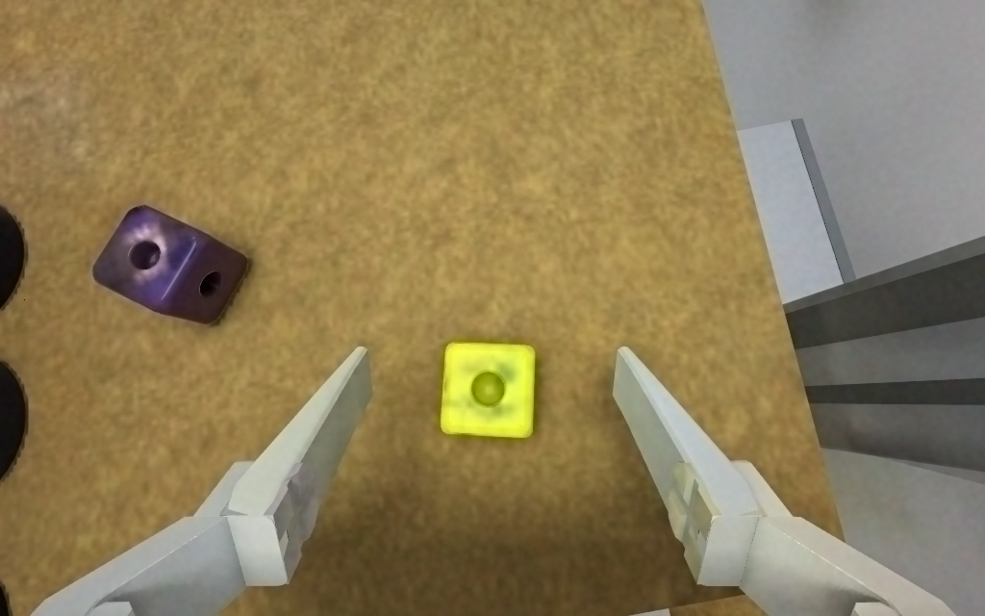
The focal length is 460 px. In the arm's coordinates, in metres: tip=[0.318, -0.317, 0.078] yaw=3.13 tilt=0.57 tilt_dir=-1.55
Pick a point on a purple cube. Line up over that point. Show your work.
Purple cube: at (177, 282)
Going straight down, the gripper lands at: (493, 372)
Offset right in the image: about -0.120 m
Offset up in the image: about 0.034 m
Image right, in the arm's axes = (cos(yaw), sin(yaw)) = (cos(3.13), sin(3.13)) = (-1.000, 0.012)
Image up, in the arm's axes = (-sin(yaw), cos(yaw)) = (-0.012, -1.000)
Move = offset right * image right + offset up * image up = -0.120 * (-1.000, 0.012) + 0.034 * (-0.012, -1.000) = (0.120, -0.035) m
Goal = tip + move = (0.318, -0.317) + (0.120, -0.035) = (0.438, -0.352) m
Distance to move = sqrt(0.120^2 + (-0.035)^2) = 0.125 m
Lined up to begin with (within 0.02 m)? 0.125 >= 0.02, so no
